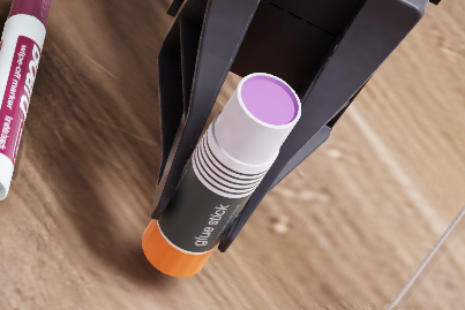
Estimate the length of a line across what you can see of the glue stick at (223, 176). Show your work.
Real size ≈ 2.7 cm
Opposite edges: (191, 155), (251, 195)
Apparent size = √((251 − 191)² + (195 − 155)²) = 72 px
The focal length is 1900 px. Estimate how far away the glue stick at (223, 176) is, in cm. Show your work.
Distance from the camera = focal length × real size / apparent size = 1900 × 2.7 / 72 = 71.2 cm
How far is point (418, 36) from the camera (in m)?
0.907
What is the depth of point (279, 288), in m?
0.778
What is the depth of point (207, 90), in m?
0.703
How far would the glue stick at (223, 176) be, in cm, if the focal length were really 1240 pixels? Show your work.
Distance from the camera = focal length × real size / apparent size = 1240 × 2.7 / 72 = 46.5 cm
